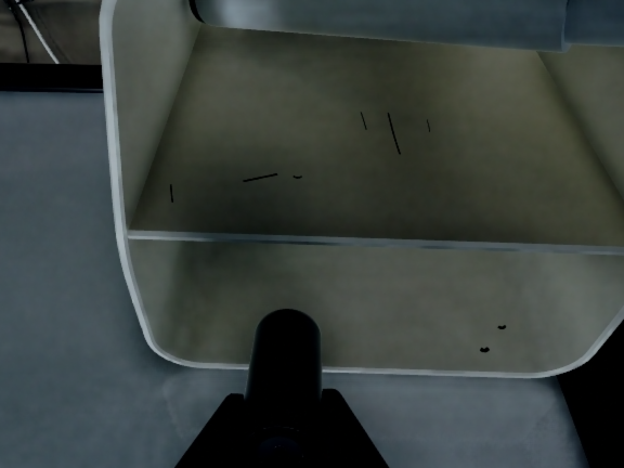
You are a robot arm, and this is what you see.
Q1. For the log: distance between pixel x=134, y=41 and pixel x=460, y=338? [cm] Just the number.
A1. 11.8

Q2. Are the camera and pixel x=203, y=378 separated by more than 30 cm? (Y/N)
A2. N

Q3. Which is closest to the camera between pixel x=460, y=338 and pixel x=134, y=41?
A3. pixel x=134, y=41

